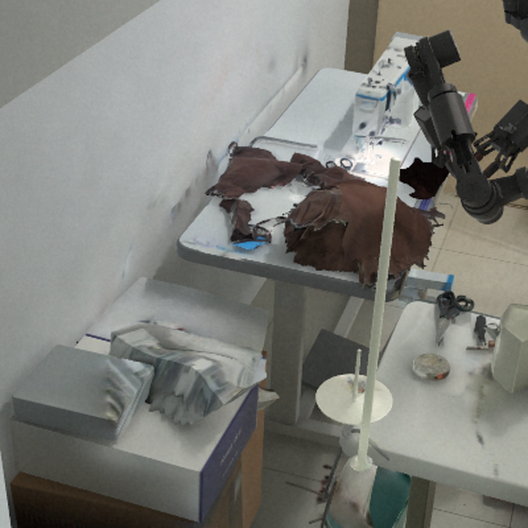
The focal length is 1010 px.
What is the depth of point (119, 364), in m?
2.011
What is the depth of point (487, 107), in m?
4.097
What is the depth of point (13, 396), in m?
1.900
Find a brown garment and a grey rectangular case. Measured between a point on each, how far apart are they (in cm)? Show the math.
Brown garment: pixel (321, 211), depth ≈ 230.7 cm
Grey rectangular case: pixel (91, 380), depth ≈ 196.2 cm
Offset in the image plane ≈ 53.8 cm
Depth offset = 230.7 - 196.2 = 34.5 cm
Straight-line distance = √(offset in the image plane² + depth offset²) = √(53.8² + 34.5²) = 63.9 cm
